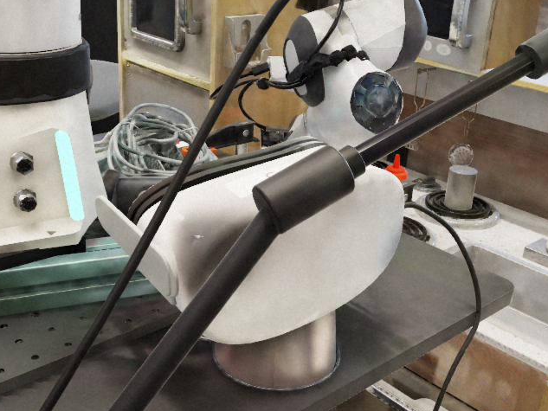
Prompt: How far does the camera sit from the grey cylinder located at column 457, row 184, in cm?
Response: 112.4

Prompt: From the camera's point of view, is the coiled grey cable located at column 129, row 125 more than 100 centimetres away? Write 1 for yes and 0 for no.
Response: 0

Prompt: Which is nearer in depth, the spot at column 299, row 22 or the spot at column 526, row 138?
Response: spot at column 299, row 22

Prompt: How much distance separates the camera from the spot at column 286, row 322, in cm?
Response: 47.1

Prompt: From where the camera sits, does the spot at column 486, row 362 lie nearer than the spot at column 15, row 374? Write 1 for yes and 0 for no.
Response: 0

